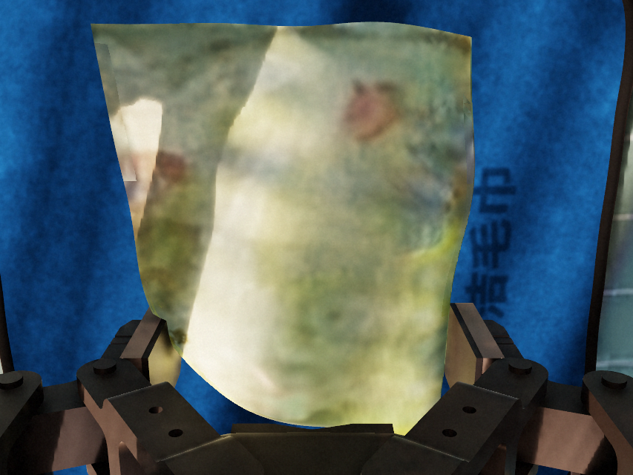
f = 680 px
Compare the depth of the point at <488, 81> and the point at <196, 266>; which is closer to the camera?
point at <196, 266>

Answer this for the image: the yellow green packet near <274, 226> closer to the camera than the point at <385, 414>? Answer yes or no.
Yes

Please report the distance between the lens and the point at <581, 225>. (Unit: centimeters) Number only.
32.3

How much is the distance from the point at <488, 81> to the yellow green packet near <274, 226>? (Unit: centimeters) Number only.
18.1

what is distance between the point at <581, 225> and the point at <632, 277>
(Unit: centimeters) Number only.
4.4

